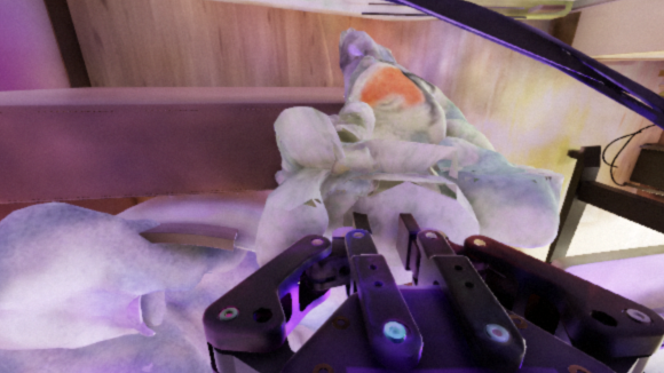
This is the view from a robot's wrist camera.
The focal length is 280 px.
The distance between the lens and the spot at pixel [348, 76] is 0.320 meters.
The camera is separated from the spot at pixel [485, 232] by 0.181 meters.
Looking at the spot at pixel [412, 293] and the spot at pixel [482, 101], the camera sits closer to the spot at pixel [412, 293].
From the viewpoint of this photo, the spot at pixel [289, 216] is 0.134 meters away.
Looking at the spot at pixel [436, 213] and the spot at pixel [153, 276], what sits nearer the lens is the spot at pixel [436, 213].
